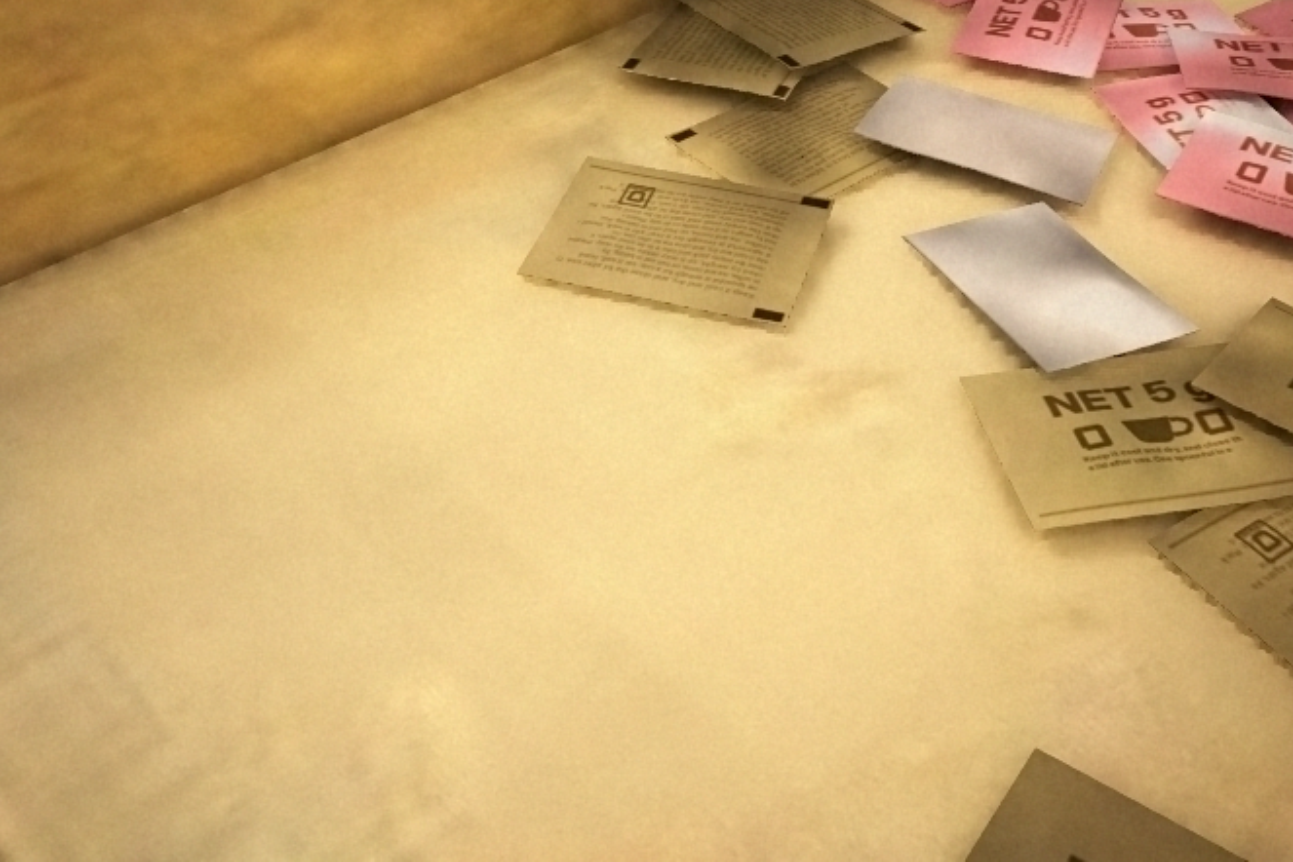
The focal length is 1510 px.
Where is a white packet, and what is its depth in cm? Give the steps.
Position in the image: (1052, 162)
Edge pixels: (877, 100), (1101, 170)
Apparent size = √((1101 - 877)² + (170 - 100)²) = 235 px
Actual size ≈ 5.8 cm
Distance from the camera = focal length × actual size / apparent size = 1510 × 5.8 / 235 = 37.3 cm
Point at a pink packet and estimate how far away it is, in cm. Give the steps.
Position in the image: (1059, 36)
Edge pixels: (973, 6), (1109, 33)
Apparent size = √((1109 - 973)² + (33 - 6)²) = 139 px
Actual size ≈ 3.8 cm
Distance from the camera = focal length × actual size / apparent size = 1510 × 3.8 / 139 = 41.3 cm
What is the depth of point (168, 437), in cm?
29.4
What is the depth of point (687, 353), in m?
0.315
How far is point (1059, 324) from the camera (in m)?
0.314
